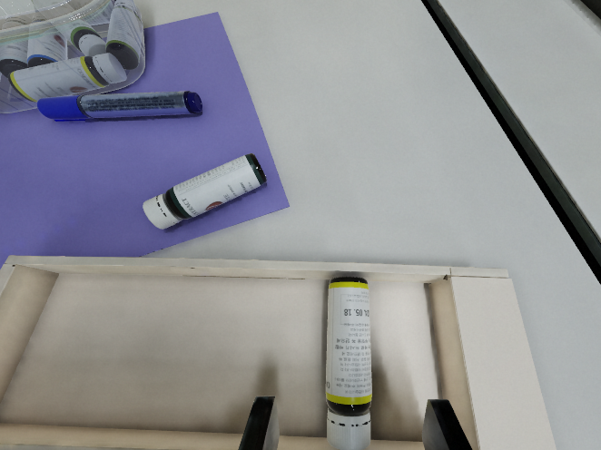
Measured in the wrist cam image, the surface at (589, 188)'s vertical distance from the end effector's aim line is 2.5 in up.
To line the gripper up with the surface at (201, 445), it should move 2.7 in to the left and 1.5 in down.
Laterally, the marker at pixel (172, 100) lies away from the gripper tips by 5.4 in to the left.
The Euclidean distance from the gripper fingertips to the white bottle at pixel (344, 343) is 1.2 in.
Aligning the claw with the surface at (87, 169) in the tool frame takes 7.9 in to the left and 3.0 in up.
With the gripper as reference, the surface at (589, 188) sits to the right.
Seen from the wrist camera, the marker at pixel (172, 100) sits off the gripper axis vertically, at 5.1 in up.
